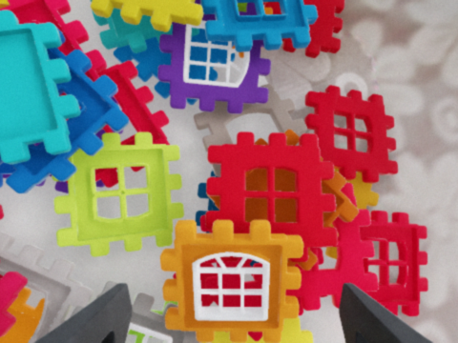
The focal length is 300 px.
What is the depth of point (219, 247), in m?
0.12
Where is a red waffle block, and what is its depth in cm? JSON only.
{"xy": [326, 103], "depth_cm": 17.1}
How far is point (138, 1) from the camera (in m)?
0.13
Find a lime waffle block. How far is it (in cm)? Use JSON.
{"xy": [93, 231], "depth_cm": 13.6}
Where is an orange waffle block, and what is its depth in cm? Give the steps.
Location: (273, 284)
Opposite edges: (165, 281), (300, 281)
Size in the image = 300 − 165 = 135 px
Real size ≈ 5.5 cm
Distance from the camera = focal length × real size ÷ size in the image = 300 × 5.5 ÷ 135 = 12.2 cm
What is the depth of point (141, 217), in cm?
14.1
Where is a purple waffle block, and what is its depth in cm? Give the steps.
Location: (182, 33)
Opposite edges: (170, 59), (270, 68)
Size in the image = √((270 − 170)² + (68 − 59)²) = 100 px
Real size ≈ 5.0 cm
Distance from the camera = focal length × real size ÷ size in the image = 300 × 5.0 ÷ 100 = 15.0 cm
